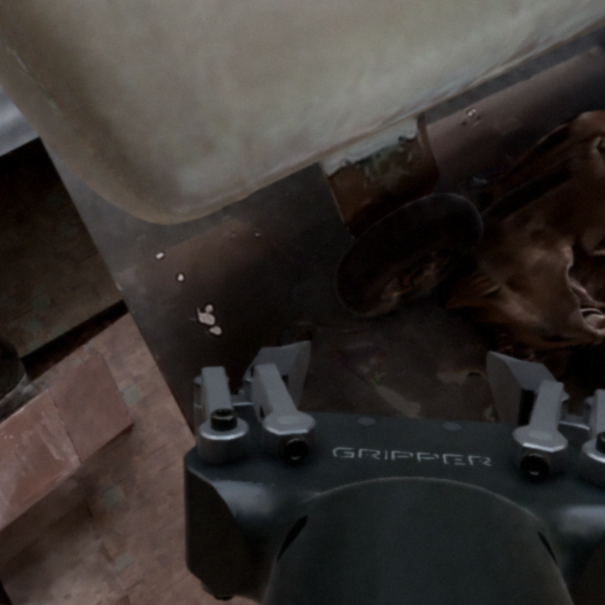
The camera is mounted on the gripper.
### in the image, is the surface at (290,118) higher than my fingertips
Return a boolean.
True.

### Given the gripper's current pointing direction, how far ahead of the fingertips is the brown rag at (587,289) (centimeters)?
About 17.1 cm along the axis.

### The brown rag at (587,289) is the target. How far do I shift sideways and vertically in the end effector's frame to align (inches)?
Go 5.1 in right and 0.5 in down.

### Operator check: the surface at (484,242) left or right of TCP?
My answer: right.

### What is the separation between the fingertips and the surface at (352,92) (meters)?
0.111 m from the fingertips.

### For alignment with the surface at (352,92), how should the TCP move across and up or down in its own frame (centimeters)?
In the end effector's frame, pointing the fingers straight at the surface at (352,92) calls for a shift of 2.0 cm left and 9.9 cm up.

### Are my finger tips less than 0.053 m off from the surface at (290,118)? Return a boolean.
False

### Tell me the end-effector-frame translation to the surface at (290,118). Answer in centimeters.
Move 4.5 cm left, 8.8 cm up and 3.4 cm forward.

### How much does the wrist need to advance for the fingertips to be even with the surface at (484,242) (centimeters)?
About 19.1 cm.

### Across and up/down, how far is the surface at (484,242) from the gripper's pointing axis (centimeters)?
In the end effector's frame, pointing the fingers straight at the surface at (484,242) calls for a shift of 6.3 cm right and 1.5 cm up.

